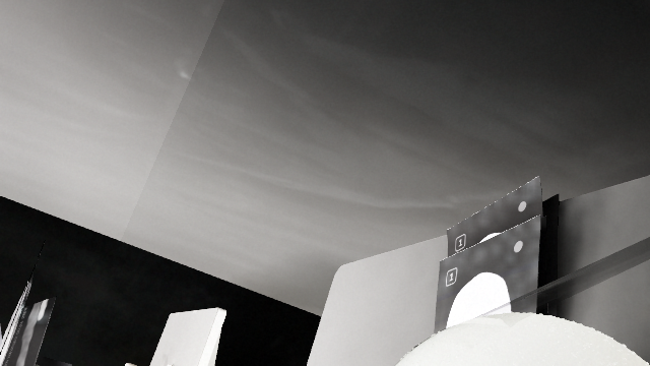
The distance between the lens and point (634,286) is 0.414 m.
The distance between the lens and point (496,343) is 0.285 m.
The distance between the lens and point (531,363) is 0.270 m.
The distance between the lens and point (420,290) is 0.687 m.
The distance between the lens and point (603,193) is 0.477 m.
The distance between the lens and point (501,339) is 0.287 m.
